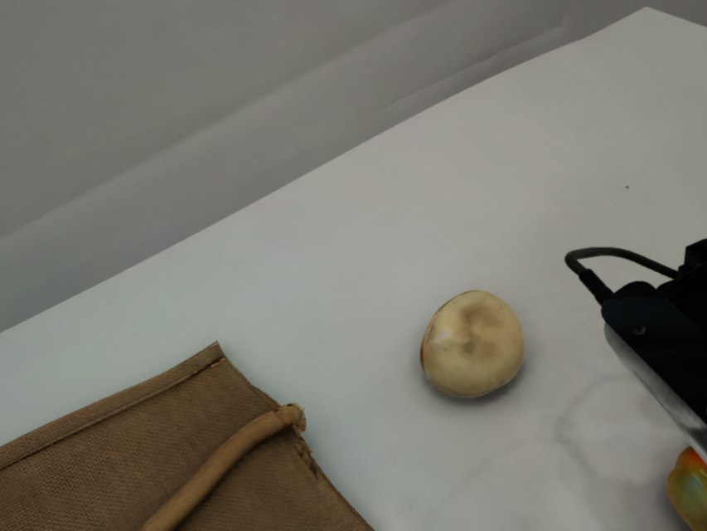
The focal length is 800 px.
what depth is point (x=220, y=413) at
Roughly 527 mm.
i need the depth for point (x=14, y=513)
495 mm, roughly.
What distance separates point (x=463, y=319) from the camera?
Its depth is about 523 mm.
